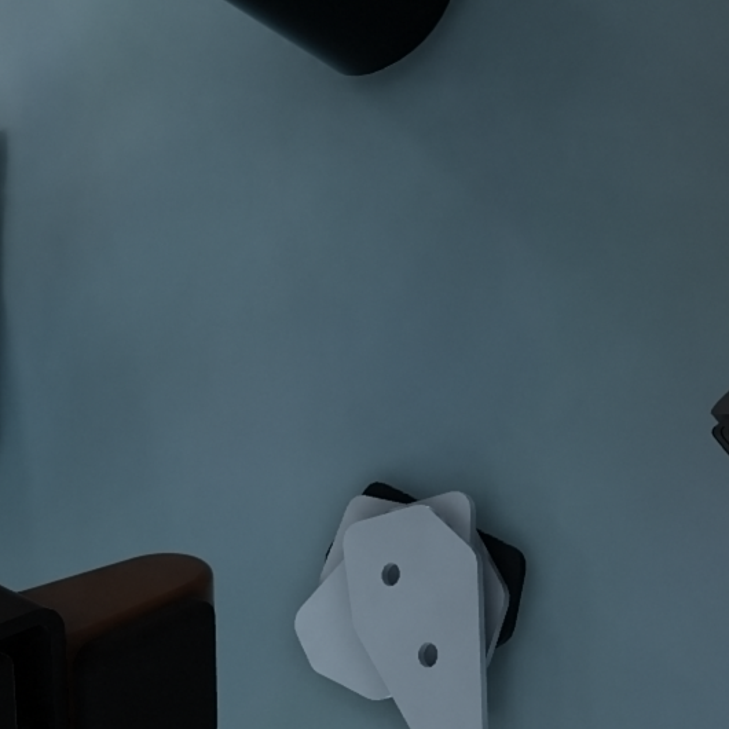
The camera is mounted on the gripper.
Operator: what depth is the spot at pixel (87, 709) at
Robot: 5.1 inches
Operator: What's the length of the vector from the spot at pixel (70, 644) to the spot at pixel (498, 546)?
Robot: 7.4 inches
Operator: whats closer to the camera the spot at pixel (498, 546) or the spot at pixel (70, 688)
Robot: the spot at pixel (70, 688)
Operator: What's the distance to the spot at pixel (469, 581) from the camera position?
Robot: 11.5 inches
